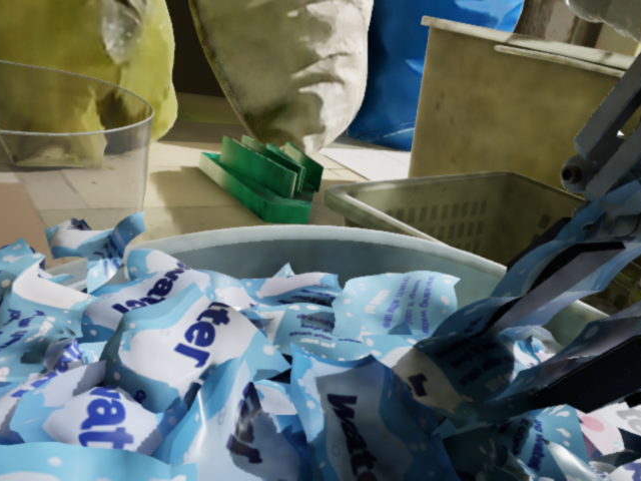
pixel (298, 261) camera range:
0.395 m
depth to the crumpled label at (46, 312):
0.228 m
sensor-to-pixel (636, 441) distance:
0.235 m
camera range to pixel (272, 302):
0.286 m
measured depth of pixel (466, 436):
0.205 m
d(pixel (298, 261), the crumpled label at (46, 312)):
0.189 m
